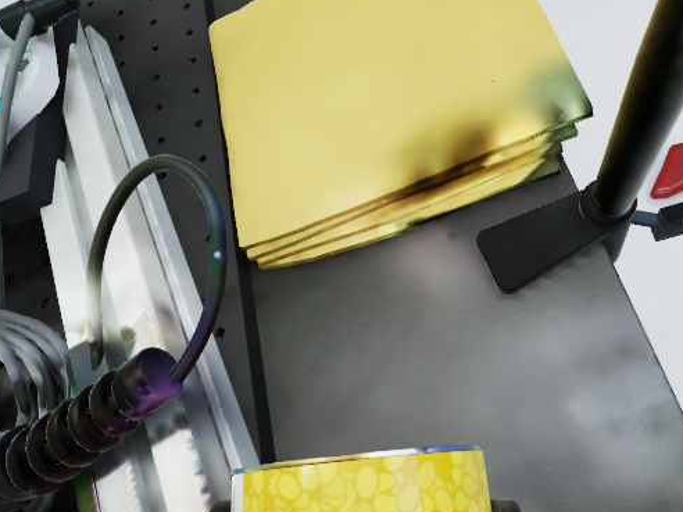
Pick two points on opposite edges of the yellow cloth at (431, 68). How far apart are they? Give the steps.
True span ≈ 16.9 cm
Opposite edges: (227, 145), (551, 24)
Apparent span = √((551 - 227)² + (145 - 24)²) = 346 px
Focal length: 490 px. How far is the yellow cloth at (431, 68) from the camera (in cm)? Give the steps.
Depth = focal length × true span / apparent span = 490 × 16.9 / 346 = 23.9 cm
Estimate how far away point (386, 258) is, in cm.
22.8
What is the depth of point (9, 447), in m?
0.16
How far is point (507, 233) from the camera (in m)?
0.21
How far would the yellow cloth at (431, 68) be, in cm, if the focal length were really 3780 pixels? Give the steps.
Depth = focal length × true span / apparent span = 3780 × 16.9 / 346 = 184.6 cm
